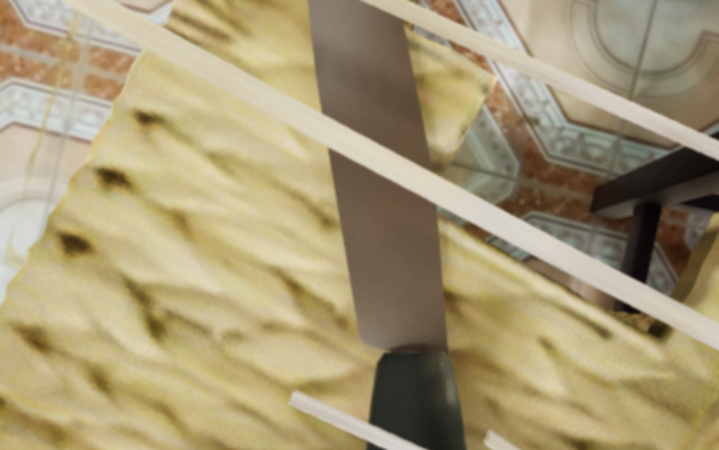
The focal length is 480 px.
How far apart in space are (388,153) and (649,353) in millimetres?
112

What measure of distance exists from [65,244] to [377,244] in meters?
0.089

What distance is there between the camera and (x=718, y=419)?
11.8 cm

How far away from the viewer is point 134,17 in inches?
2.26

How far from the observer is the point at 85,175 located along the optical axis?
142mm

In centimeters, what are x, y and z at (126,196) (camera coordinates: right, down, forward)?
(-6.2, -0.5, 14.0)

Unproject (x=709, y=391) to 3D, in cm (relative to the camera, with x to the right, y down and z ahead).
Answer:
(9.8, 4.6, 11.8)

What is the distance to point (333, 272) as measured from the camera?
0.133m

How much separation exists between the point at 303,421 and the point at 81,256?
0.075m

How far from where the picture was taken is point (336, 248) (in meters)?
0.134

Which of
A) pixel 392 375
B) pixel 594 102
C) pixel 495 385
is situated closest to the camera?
pixel 594 102

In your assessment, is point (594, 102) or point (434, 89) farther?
point (434, 89)

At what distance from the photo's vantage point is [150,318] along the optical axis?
135 mm

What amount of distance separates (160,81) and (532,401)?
134mm

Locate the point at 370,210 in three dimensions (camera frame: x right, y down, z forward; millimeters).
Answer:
(3, -2, 108)

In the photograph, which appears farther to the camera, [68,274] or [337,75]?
[68,274]

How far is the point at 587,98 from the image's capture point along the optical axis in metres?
0.052

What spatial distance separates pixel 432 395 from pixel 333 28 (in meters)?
0.081

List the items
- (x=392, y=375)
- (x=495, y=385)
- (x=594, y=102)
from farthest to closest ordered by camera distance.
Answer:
1. (x=495, y=385)
2. (x=392, y=375)
3. (x=594, y=102)

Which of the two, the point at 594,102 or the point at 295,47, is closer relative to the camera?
the point at 594,102

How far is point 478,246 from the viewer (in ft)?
0.427

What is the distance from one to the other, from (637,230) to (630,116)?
1.435ft

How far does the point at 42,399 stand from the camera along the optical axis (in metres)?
0.134
